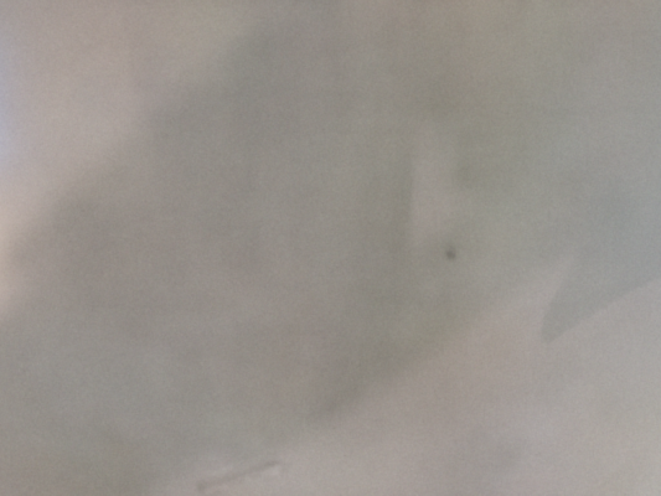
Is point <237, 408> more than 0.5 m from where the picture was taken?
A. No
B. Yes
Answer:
A.
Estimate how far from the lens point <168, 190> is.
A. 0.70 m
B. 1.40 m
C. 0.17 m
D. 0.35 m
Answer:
C.
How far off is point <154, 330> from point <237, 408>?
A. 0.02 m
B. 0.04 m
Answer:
B.
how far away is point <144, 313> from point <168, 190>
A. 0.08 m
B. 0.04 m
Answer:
B.
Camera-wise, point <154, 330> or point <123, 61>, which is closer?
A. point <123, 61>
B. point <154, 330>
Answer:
A.
